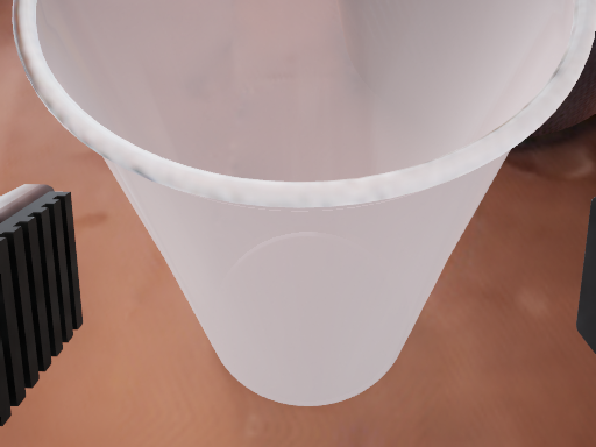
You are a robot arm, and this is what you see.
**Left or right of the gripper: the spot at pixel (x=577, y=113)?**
Right.

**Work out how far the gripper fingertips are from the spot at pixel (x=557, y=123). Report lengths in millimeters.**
Around 119 mm.

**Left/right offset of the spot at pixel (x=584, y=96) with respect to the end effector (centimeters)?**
Right 6.9 cm.

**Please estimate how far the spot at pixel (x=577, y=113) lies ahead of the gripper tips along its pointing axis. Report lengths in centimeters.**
Around 9.9 cm.

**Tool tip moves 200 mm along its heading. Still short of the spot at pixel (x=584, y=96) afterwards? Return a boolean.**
False

